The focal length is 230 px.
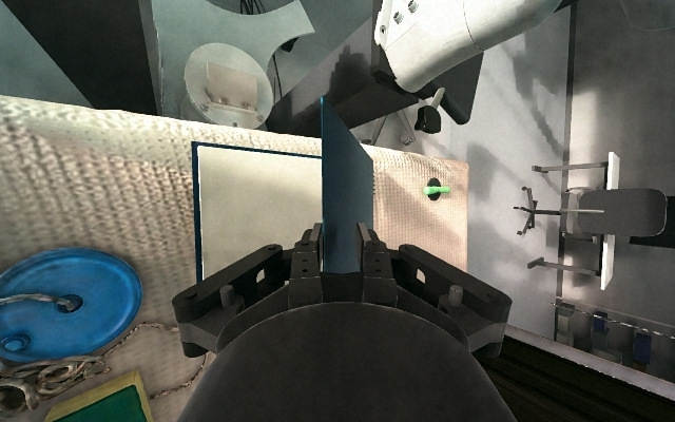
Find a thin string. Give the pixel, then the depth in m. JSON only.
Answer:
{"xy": [43, 379], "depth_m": 0.211}

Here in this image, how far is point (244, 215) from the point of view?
12.15 inches

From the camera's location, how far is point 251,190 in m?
0.31

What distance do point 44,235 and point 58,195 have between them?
0.128 feet

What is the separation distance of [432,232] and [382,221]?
7.56 inches

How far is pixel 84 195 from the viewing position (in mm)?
232

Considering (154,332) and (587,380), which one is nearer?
(154,332)

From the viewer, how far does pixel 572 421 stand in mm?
716

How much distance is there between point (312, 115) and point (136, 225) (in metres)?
0.52

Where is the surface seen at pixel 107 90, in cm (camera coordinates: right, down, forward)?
(-52.3, -27.4, 52.6)

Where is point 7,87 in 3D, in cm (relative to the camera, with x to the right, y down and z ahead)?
(-92.9, -34.9, 65.2)

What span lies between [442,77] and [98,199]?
1.18 meters

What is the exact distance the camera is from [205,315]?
0.09 metres

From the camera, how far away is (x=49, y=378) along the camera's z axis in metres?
0.21

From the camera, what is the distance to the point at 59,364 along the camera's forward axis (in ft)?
0.71

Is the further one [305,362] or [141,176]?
[141,176]

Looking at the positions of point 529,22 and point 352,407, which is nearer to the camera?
point 352,407

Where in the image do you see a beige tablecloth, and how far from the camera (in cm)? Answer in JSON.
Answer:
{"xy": [83, 191], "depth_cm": 23.1}

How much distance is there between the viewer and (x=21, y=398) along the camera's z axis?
0.21m
